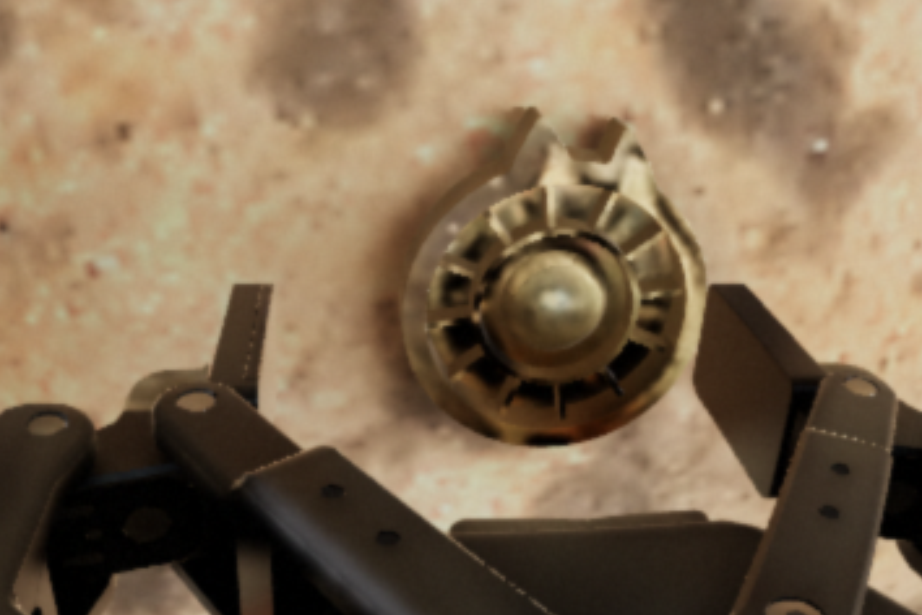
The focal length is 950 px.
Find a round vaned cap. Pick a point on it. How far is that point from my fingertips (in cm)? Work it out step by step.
Where the fingertips would meet: pixel (488, 311), depth ≈ 17.2 cm
Round vaned cap: pixel (563, 324), depth ≈ 19.6 cm
Forward = object depth − fingertip depth = 19.6 − 17.2 = 2.4 cm
Right of the fingertips ≈ 2.0 cm
Down from the fingertips ≈ 0.4 cm
Straight-line distance = √(forward² + right² + down²) = √(2.4² + 2.0² + 0.4²) = 3.1 cm
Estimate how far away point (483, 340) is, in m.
0.199
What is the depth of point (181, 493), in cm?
11.4
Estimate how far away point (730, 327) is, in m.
0.148
